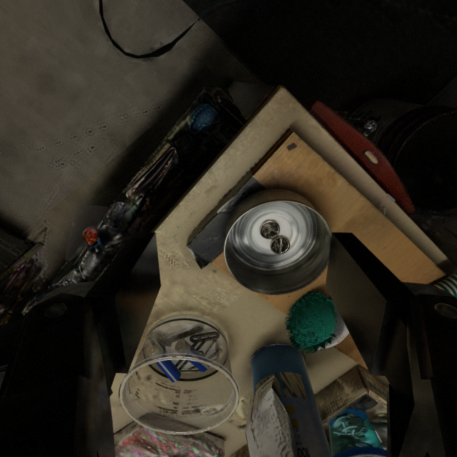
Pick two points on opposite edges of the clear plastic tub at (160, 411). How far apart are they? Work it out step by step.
Physical span ≈ 12.1 cm
Opposite edges: (159, 320), (190, 434)
Apparent span = sqrt((190 - 159)^2 + (434 - 320)^2) = 118 px
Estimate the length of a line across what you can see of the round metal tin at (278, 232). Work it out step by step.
Physical span ≈ 9.2 cm
Opposite edges: (270, 294), (284, 189)
Apparent span = sqrt((284 - 270)^2 + (294 - 189)^2) = 106 px
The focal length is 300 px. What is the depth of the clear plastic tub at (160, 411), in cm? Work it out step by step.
Distance from the camera = focal length * physical span / apparent span = 300 * 12.1 / 118 = 30.8 cm
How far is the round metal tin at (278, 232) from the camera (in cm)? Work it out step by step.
Distance from the camera = focal length * physical span / apparent span = 300 * 9.2 / 106 = 26.0 cm
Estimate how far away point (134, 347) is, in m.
0.077
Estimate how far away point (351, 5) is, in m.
0.976
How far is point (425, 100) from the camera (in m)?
1.106
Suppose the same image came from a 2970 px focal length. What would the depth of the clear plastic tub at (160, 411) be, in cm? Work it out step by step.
Distance from the camera = focal length * physical span / apparent span = 2970 * 12.1 / 118 = 304.6 cm
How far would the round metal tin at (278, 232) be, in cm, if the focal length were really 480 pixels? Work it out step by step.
Distance from the camera = focal length * physical span / apparent span = 480 * 9.2 / 106 = 41.7 cm
